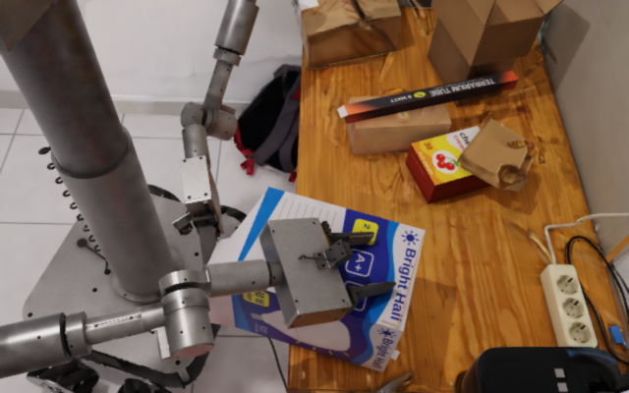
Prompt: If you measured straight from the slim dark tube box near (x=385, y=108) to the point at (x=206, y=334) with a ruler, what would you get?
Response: 65 centimetres

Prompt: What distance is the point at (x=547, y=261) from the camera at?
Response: 111 centimetres

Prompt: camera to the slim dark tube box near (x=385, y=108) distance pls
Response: 116 centimetres

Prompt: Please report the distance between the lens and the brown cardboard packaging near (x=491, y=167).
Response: 111 centimetres

